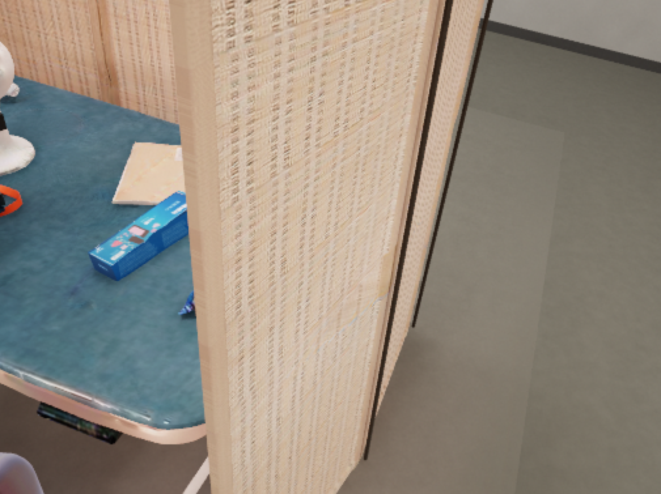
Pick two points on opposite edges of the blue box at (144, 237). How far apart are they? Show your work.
Actual span ~ 7.3 cm
Endpoints: (133, 221), (156, 255)
Span in the image = sqrt((156 - 133)**2 + (255 - 221)**2) = 41 px
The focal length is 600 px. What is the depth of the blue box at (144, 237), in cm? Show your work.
Distance from the camera = focal length * actual span / span in the image = 600 * 7.3 / 41 = 106.8 cm
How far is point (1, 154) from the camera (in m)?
1.18
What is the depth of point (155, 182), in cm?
120.9
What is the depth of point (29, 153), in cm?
121.8
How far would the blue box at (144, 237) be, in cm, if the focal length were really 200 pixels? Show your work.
Distance from the camera = focal length * actual span / span in the image = 200 * 7.3 / 41 = 35.6 cm
